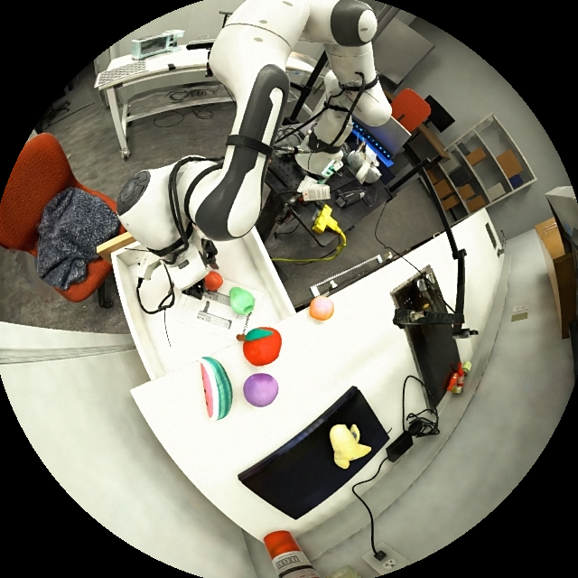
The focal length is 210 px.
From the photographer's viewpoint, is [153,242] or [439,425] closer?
[153,242]

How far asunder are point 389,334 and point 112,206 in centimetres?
121.5

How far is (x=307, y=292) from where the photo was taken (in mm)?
1458

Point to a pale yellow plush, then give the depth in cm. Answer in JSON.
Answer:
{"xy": [349, 438], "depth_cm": 34.2}

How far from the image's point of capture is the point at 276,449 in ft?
1.18

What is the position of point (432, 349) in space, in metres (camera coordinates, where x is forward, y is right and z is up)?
(0.578, 0.495, -0.211)

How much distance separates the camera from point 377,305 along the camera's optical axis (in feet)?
1.75

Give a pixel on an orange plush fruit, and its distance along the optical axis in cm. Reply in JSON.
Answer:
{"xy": [322, 309], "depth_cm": 42.6}

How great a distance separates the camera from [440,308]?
64.1 centimetres

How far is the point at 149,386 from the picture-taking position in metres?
0.31

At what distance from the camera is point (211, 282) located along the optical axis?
509 millimetres

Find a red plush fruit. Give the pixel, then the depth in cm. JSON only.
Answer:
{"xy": [268, 343], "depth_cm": 34.0}

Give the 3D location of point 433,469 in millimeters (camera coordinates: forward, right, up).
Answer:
(346, 440, -547)

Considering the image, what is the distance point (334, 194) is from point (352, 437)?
0.81 metres

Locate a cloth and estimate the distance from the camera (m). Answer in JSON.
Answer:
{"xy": [60, 265], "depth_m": 0.509}

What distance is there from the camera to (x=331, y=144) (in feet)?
1.40

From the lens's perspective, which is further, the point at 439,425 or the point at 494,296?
the point at 494,296

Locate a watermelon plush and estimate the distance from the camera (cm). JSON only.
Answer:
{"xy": [219, 392], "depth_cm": 31.8}

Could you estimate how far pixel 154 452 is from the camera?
1.044 feet

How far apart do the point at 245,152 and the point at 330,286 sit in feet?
1.89

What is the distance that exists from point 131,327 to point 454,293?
115.6cm

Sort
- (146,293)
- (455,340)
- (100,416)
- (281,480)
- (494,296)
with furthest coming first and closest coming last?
1. (494,296)
2. (455,340)
3. (146,293)
4. (281,480)
5. (100,416)
